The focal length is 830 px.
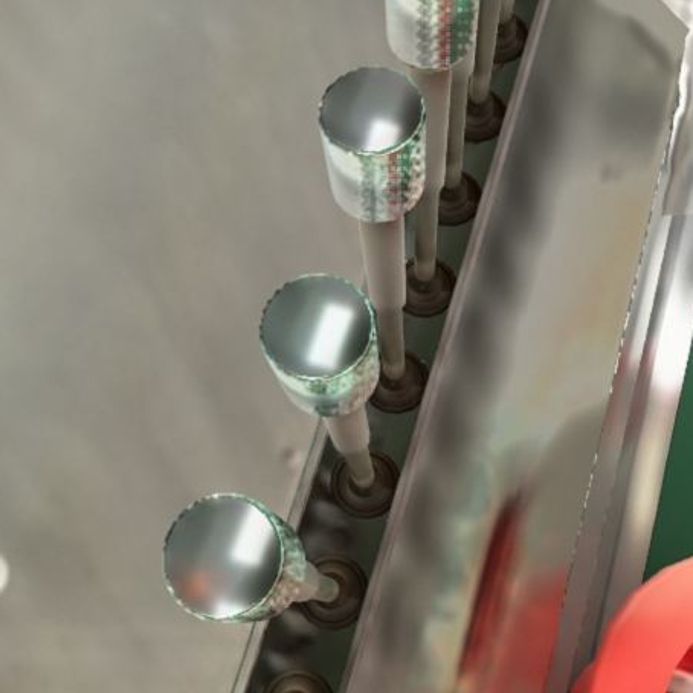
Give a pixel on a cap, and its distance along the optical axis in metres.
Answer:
(367,103), 0.194 metres

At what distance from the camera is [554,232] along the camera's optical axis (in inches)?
16.17

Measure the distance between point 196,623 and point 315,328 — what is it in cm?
23.0

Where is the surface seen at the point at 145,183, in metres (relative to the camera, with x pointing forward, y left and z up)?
(0.432, 0.105, 0.085)

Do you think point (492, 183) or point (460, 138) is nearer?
point (460, 138)

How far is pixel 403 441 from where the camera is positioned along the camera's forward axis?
41.9cm

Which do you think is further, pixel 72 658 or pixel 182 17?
pixel 182 17

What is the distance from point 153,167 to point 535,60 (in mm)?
209

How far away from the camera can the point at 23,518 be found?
1.253ft

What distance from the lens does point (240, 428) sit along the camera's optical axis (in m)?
0.388

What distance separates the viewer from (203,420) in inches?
15.36

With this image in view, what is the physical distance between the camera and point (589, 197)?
416 mm

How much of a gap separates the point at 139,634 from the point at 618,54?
1.228 ft

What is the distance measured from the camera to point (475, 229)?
15.65 inches

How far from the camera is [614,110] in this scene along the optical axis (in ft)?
1.412

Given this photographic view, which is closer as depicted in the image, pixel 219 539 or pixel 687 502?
pixel 219 539

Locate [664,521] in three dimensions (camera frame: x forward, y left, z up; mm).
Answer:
(424, -162, -89)

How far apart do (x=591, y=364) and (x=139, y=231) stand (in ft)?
0.767
